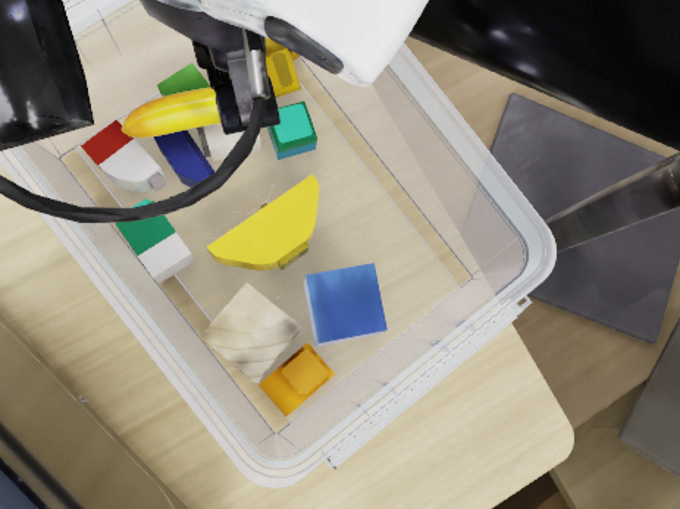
Q: Can u tell how long the orange brick seen at column 291, row 395 is
A: Roughly 4.9 centimeters.
Q: Please tell me the depth of the blue toy seen at column 334, row 313 as seen from the camera.
A: Roughly 56.6 centimeters.
Q: Across, is the orange brick seen at column 291, row 395 bigger than 2 centimeters? (Y/N)
A: Y.
Q: Estimate how far the yellow toy seen at column 199, row 110 lies from the blue toy seen at column 334, row 313 in the physical scene.
A: Roughly 17.6 centimeters.
Q: Determine whether the red white toy block seen at column 113, row 162 is narrower than 5 centimeters. (Y/N)
A: Y.
